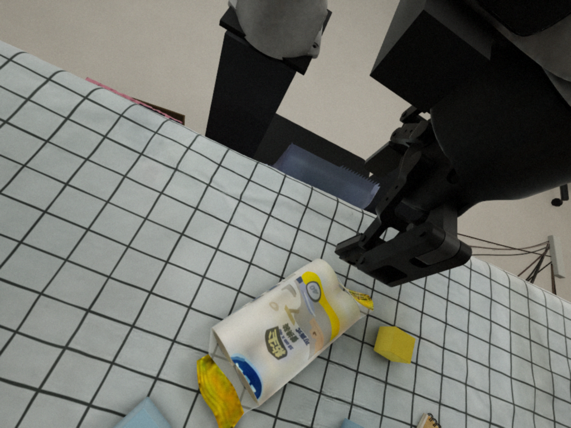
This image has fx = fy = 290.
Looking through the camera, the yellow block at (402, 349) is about 382 millimetres away.
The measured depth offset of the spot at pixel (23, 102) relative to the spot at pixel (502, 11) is 266 millimetres.
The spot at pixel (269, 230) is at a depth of 410 millimetres.
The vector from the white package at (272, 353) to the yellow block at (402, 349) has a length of 184 millimetres.
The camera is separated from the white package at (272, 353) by 313 millimetres.
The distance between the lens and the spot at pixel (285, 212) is 426 millimetres.
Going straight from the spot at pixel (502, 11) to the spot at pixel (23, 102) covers 470 millimetres.
